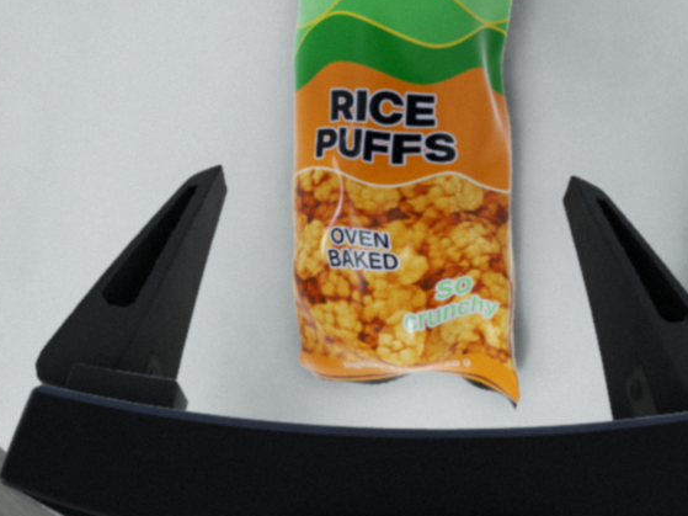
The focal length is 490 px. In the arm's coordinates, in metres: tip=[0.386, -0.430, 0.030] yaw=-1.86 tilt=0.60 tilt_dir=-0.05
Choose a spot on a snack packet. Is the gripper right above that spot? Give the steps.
Snack packet: pixel (362, 171)
Where the gripper would land: (413, 180)
Offset right in the picture ≈ -0.017 m
Offset up in the picture ≈ 0.002 m
Picture right, in the arm's axes = (cos(yaw), sin(yaw)) = (cos(-1.86), sin(-1.86)) = (-0.285, -0.958)
Picture up, in the arm's axes = (-sin(yaw), cos(yaw)) = (0.958, -0.285)
Move = offset right · picture right + offset up · picture up = -0.017 · (-0.285, -0.958) + 0.002 · (0.958, -0.285) = (0.007, 0.016) m
New position = tip + move = (0.386, -0.430) + (0.007, 0.016) = (0.393, -0.414) m
Distance to move = √(0.007² + 0.016²) = 0.017 m
Lined up (within 0.02 m)? 0.017 < 0.02, so yes
